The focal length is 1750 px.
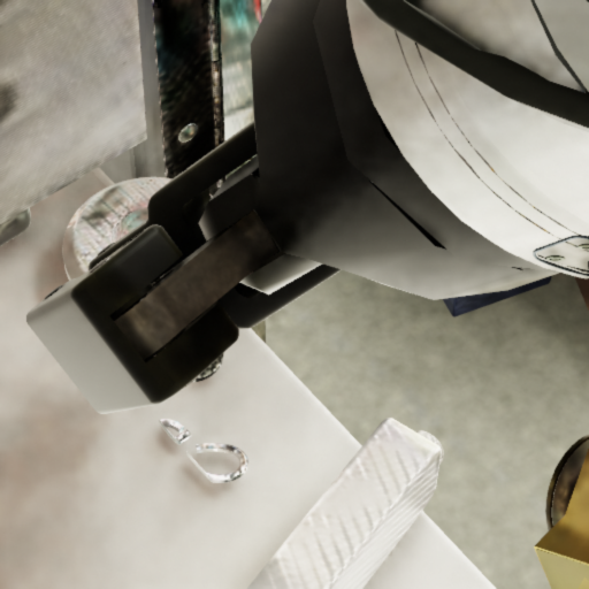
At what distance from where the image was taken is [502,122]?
0.238 metres

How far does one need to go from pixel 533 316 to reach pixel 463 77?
1911mm

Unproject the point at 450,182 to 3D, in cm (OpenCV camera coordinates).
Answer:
(2.3, -1.6, 25.7)

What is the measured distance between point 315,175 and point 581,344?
6.038 feet

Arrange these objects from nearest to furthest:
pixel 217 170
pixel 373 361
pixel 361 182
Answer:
pixel 361 182
pixel 217 170
pixel 373 361

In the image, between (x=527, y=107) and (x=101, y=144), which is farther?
(x=101, y=144)

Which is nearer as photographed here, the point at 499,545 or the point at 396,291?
the point at 499,545

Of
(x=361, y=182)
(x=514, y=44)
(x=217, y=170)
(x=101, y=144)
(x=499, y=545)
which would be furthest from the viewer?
(x=499, y=545)

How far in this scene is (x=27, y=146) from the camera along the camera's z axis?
15.61 inches

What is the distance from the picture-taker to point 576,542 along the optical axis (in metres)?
0.275

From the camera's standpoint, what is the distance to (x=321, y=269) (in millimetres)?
351

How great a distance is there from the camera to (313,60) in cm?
29.1

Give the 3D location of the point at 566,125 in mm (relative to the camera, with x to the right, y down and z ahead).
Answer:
(35, -22, 228)

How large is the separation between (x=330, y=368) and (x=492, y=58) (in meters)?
1.857

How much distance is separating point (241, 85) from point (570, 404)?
1.635 meters

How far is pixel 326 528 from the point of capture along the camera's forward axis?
0.382 meters

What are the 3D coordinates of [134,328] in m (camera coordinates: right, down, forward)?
(-0.029, 0.006, 0.320)

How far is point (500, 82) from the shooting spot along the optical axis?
22.9 cm

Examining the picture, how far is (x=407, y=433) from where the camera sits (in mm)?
397

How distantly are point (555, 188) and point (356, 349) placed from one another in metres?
1.861

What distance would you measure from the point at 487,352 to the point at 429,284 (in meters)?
1.800

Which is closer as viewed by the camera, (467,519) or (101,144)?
(101,144)

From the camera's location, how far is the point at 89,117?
15.93 inches
